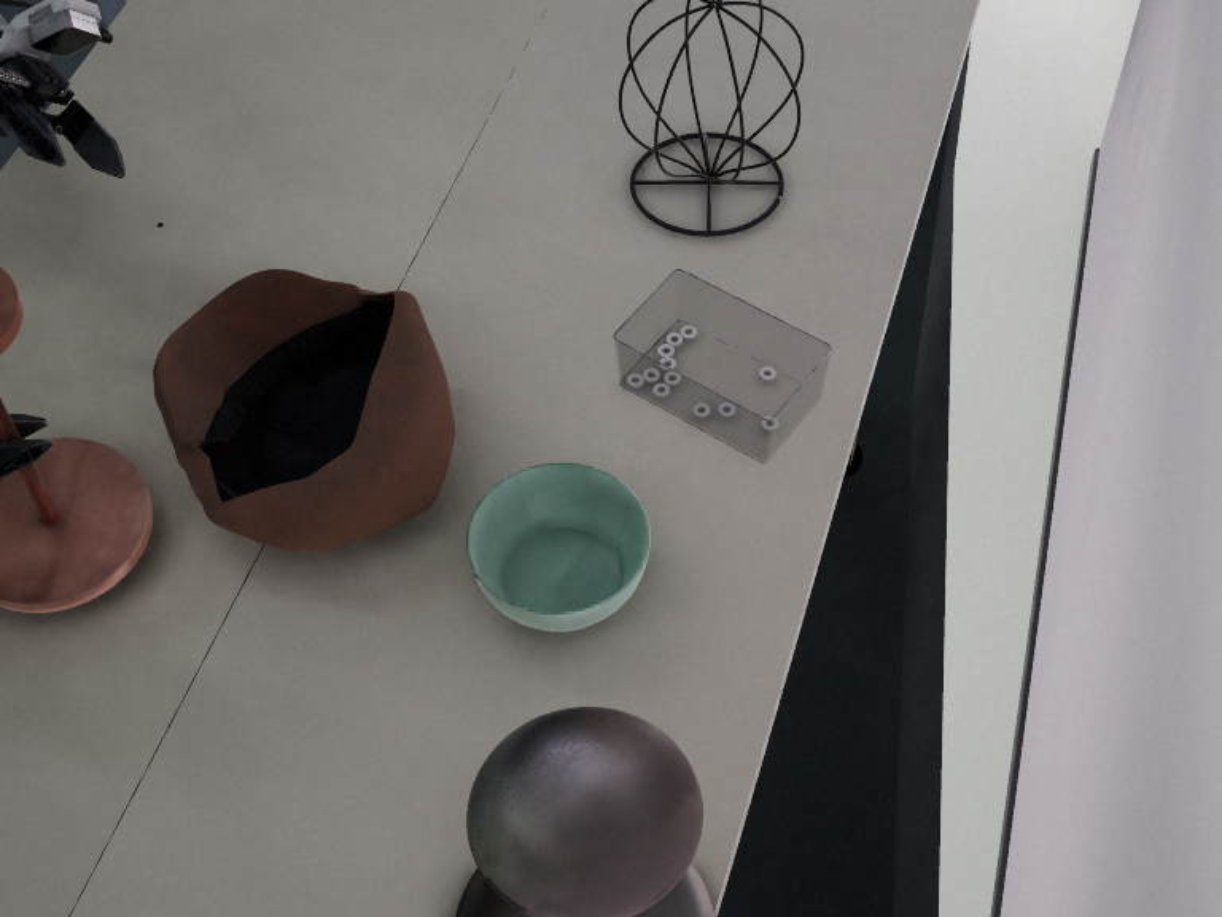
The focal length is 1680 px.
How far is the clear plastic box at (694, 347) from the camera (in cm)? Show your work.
Physical size ≈ 15.8 cm
Edge pixels: (631, 313), (809, 411)
Size in the image = √((809 - 631)² + (411 - 313)²) = 203 px
Depth = focal length × physical size / size in the image = 1680 × 15.8 / 203 = 130.8 cm
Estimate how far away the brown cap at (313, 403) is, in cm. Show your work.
Physical size ≈ 20.5 cm
Edge pixels: (176, 455), (438, 357)
Size in the image = √((438 - 176)² + (455 - 357)²) = 280 px
Depth = focal length × physical size / size in the image = 1680 × 20.5 / 280 = 123.0 cm
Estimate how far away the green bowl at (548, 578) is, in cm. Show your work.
Physical size ≈ 13.0 cm
Edge pixels: (466, 546), (650, 546)
Size in the image = 650 - 466 = 184 px
Depth = focal length × physical size / size in the image = 1680 × 13.0 / 184 = 118.7 cm
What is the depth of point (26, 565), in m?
1.219
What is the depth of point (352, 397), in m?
1.316
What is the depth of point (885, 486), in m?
2.238
